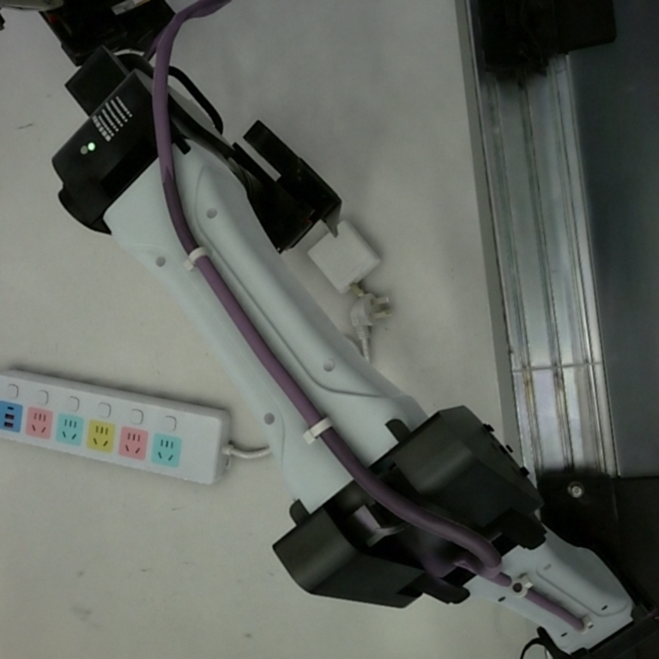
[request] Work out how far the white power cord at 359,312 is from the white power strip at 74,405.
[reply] about 14.0 inches
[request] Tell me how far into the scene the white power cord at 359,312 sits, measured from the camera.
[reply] about 24.2 inches
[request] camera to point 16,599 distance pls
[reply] about 29.4 inches
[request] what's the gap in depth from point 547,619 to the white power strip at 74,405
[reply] about 12.0 inches
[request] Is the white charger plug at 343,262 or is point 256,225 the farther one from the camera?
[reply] the white charger plug at 343,262
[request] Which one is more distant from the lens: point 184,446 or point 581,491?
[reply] point 184,446
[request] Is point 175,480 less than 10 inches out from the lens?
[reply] nope
